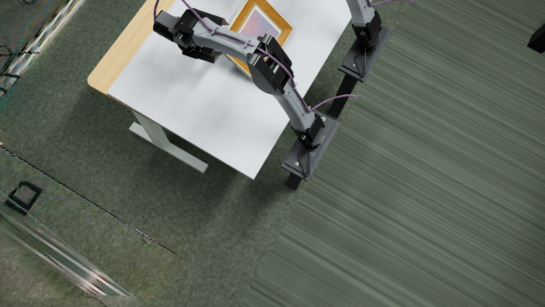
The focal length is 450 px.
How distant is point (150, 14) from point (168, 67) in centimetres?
22.9

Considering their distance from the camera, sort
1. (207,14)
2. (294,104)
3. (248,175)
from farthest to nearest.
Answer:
(248,175), (207,14), (294,104)

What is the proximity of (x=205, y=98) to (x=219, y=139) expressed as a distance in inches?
5.82

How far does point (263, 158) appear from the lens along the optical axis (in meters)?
1.447

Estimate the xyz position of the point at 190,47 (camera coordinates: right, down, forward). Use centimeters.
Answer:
(-22.2, -28.7, 122.0)

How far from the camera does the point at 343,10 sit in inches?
63.54

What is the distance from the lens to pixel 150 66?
4.966ft

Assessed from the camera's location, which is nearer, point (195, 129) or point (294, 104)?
point (294, 104)

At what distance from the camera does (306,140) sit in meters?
1.331

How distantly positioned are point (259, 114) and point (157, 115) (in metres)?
0.332

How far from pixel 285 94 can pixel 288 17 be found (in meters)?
0.534

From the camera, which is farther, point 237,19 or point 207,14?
point 237,19

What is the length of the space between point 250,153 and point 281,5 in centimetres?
55.9

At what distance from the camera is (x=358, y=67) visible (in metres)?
1.523

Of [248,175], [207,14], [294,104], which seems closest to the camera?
[294,104]

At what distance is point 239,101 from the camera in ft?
4.909

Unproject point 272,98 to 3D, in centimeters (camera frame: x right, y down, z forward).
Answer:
(-0.1, -18.4, 150.6)

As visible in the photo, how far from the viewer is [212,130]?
146.3cm

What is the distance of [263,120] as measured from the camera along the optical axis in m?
1.482

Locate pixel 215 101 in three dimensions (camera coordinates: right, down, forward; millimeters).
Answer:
(-189, -173, 1492)

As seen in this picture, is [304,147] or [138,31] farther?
[138,31]

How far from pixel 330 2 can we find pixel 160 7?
606mm

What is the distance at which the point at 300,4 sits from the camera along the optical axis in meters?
1.611
